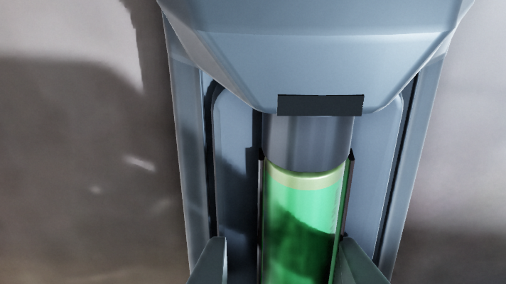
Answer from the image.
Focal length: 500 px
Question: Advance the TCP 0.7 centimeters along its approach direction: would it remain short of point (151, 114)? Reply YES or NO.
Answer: YES

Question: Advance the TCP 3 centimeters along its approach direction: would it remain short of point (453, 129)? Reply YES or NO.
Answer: NO

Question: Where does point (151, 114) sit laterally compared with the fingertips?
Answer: left 3 centimeters

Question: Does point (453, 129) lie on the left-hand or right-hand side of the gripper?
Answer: right

